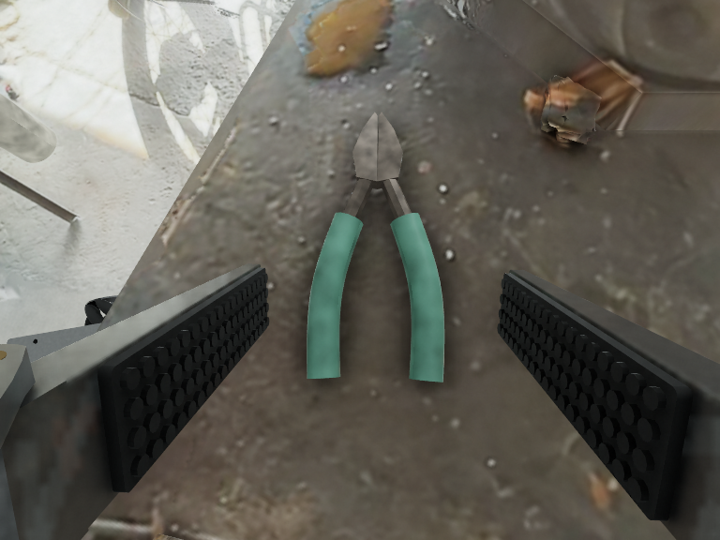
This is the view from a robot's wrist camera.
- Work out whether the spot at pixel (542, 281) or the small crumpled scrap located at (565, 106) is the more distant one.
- The small crumpled scrap located at (565, 106).
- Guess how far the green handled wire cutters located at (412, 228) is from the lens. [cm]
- 15.9 centimetres.
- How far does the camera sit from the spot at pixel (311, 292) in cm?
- 15.8 centimetres.
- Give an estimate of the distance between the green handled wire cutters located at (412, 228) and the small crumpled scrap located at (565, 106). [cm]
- 9.1 centimetres.
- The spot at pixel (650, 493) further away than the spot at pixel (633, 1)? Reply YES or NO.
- NO.
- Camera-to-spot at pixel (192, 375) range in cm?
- 7.7 centimetres.
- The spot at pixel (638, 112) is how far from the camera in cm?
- 16.7 centimetres.
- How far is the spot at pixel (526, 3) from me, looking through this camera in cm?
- 16.7 centimetres.
